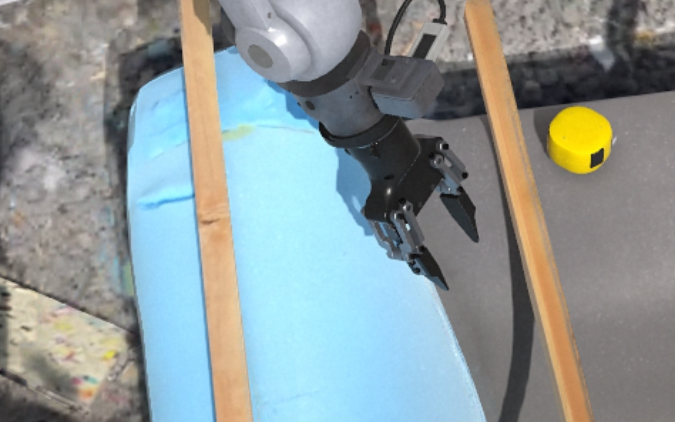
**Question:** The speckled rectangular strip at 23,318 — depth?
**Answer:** approximately 2.5 meters

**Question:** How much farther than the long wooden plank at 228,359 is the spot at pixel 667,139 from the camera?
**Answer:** approximately 0.4 meters

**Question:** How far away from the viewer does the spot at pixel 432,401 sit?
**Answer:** approximately 1.7 meters

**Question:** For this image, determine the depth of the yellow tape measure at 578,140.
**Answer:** approximately 1.9 meters

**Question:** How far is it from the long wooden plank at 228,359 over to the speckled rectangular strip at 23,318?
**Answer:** approximately 1.0 meters

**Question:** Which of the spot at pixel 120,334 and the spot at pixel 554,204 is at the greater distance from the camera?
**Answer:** the spot at pixel 120,334

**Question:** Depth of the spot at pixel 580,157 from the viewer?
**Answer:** approximately 1.9 meters

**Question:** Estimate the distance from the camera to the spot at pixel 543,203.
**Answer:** approximately 1.9 meters

